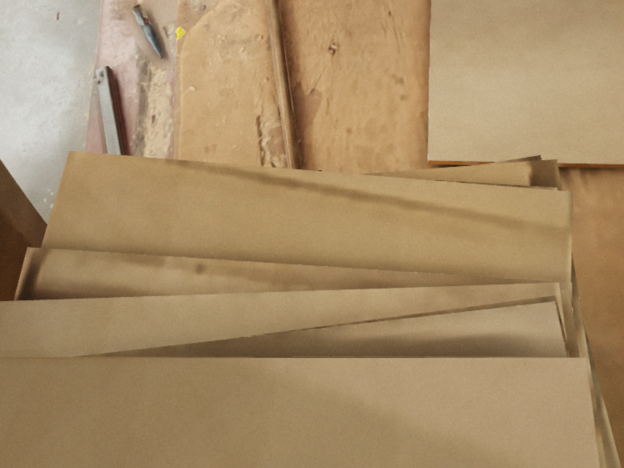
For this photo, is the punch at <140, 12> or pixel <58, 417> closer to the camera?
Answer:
pixel <58, 417>
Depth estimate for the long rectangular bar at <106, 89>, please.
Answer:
883 mm
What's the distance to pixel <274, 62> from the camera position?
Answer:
700 mm
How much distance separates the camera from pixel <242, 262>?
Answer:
347 mm
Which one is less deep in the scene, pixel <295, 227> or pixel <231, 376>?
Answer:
pixel <231, 376>
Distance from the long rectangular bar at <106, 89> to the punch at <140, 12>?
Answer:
141 mm
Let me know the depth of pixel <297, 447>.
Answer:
211 mm
